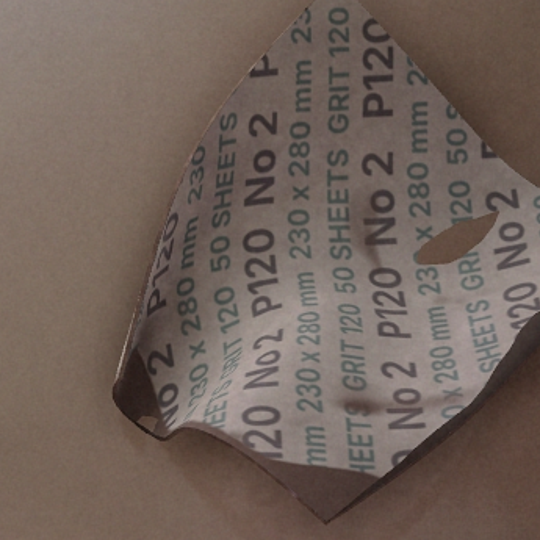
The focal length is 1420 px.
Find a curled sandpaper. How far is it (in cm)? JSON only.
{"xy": [287, 373], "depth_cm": 29.4}
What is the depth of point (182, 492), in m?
0.30
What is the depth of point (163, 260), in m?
0.32
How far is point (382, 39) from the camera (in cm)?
33.1
